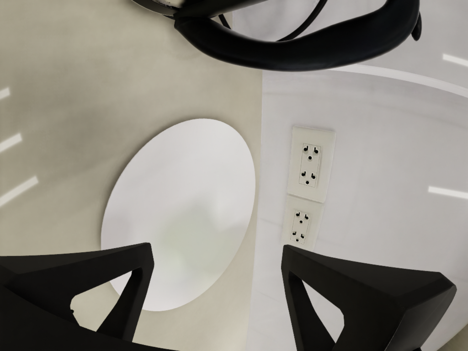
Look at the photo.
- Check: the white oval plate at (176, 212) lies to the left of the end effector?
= yes
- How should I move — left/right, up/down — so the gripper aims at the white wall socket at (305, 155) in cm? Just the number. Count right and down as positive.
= (+12.3, -2.6)
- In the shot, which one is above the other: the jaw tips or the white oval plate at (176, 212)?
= the white oval plate at (176, 212)
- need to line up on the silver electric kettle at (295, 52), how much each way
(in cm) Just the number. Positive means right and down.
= (+4.7, -11.1)
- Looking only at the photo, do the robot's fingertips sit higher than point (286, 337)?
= yes
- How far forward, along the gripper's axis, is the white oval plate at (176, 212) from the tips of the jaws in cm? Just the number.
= 14.2
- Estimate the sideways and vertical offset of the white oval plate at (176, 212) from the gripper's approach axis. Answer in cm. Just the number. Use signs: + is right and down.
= (-6.0, +3.3)
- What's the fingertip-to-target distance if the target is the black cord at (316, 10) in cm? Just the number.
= 22.0
